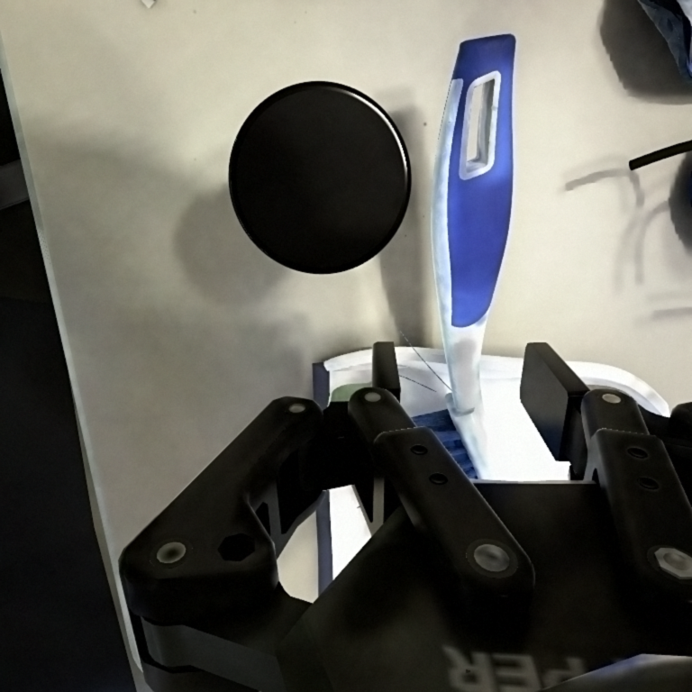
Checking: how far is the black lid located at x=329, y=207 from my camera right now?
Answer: 135 mm
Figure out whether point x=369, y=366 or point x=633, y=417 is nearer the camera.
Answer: point x=633, y=417
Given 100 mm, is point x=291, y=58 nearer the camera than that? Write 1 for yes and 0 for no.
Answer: 0
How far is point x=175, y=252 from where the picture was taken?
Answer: 233 mm
